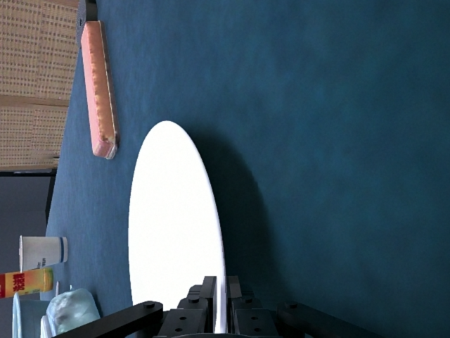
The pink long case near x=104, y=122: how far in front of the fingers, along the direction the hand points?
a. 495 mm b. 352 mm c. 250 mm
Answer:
c
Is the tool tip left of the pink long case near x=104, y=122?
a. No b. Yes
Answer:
a
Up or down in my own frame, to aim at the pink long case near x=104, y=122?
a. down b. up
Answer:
b
